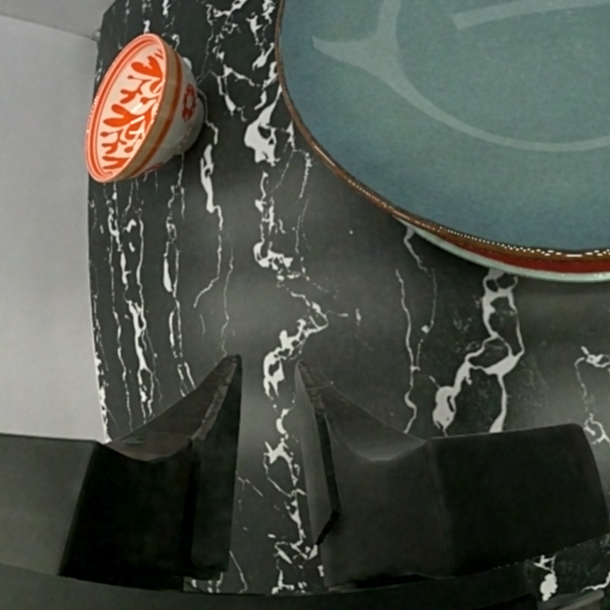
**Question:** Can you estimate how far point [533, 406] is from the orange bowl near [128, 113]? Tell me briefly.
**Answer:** Approximately 345 millimetres.

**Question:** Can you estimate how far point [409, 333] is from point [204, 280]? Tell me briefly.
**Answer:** Approximately 150 millimetres.

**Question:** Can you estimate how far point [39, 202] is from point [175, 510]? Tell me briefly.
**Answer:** Approximately 488 millimetres.

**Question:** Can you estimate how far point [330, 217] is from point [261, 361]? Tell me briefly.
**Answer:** Approximately 96 millimetres.

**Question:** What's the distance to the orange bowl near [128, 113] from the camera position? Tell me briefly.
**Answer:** 288 millimetres, roughly.

